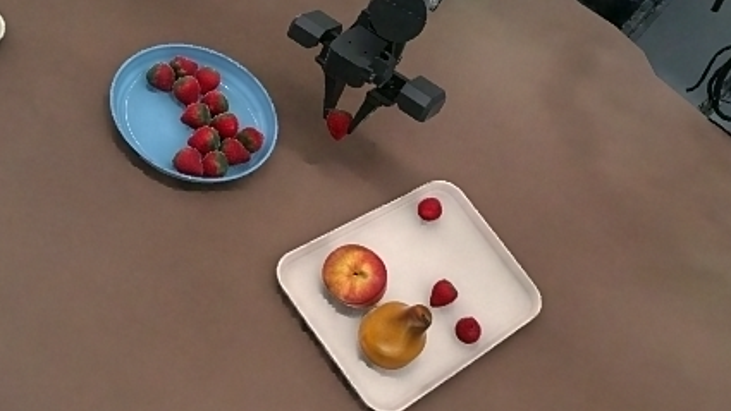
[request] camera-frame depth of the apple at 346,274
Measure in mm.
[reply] 1090
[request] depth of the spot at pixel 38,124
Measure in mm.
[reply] 1107
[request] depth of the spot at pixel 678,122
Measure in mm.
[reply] 1553
